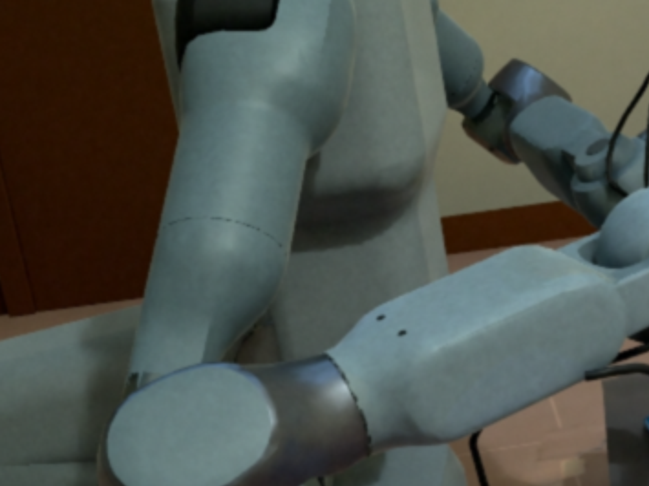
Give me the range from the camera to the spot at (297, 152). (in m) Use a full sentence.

The camera is separated from the spot at (297, 152) by 0.943 m.

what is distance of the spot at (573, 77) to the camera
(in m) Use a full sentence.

The range from the camera to the spot at (573, 77) is 3.110 m.

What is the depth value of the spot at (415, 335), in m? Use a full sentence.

Judging by eye, the spot at (415, 335) is 0.844 m from the camera.

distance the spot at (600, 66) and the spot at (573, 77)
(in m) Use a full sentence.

Measured in 3D, the distance from the spot at (600, 66) to the spot at (573, 77) is 0.065 m.

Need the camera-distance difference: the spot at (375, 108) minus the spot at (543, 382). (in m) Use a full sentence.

The depth gap between the spot at (543, 382) and the farther spot at (375, 108) is 0.225 m.

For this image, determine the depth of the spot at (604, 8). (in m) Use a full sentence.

In this image, the depth of the spot at (604, 8) is roughly 3.060 m.

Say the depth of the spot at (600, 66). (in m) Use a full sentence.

The z-distance from the camera to the spot at (600, 66) is 3.093 m.

